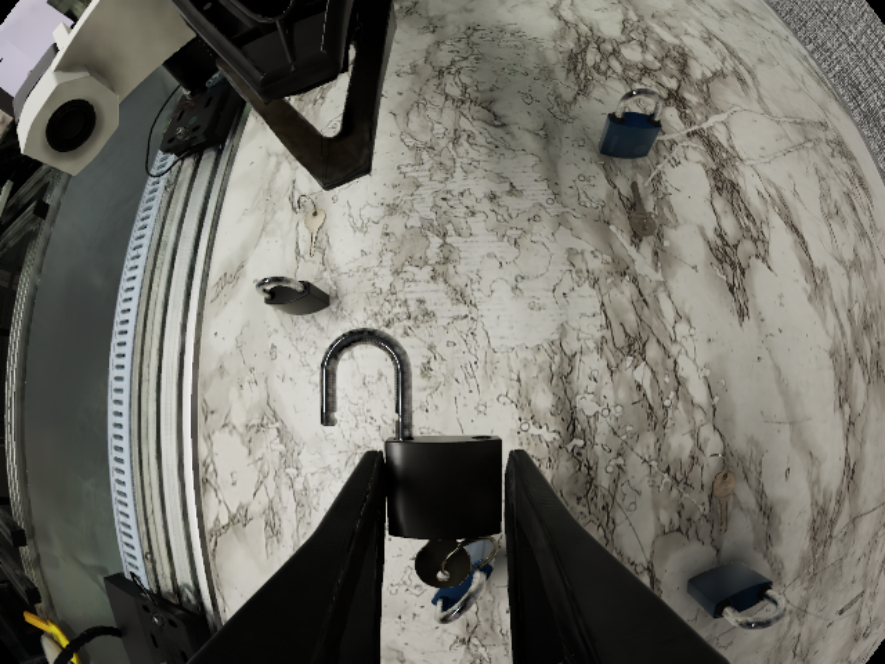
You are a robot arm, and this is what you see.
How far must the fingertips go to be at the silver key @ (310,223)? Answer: 8.1in
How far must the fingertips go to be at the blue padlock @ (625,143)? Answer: 9.0in
